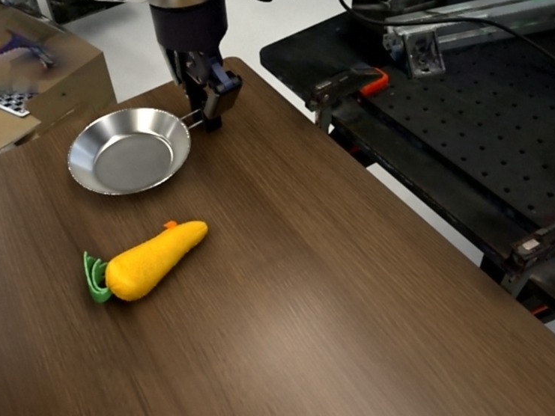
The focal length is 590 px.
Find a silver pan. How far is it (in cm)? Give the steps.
Pixel: (100, 163)
Opposite edges: (69, 150), (189, 150)
Size in the image = 189 - 69 = 120 px
Real size ~ 13.6 cm
Depth = focal length * real size / size in the image = 590 * 13.6 / 120 = 66.9 cm
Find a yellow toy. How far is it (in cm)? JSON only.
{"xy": [136, 269], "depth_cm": 51.1}
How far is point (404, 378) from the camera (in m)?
0.451
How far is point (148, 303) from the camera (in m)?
0.529
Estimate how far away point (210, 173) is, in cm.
63.9
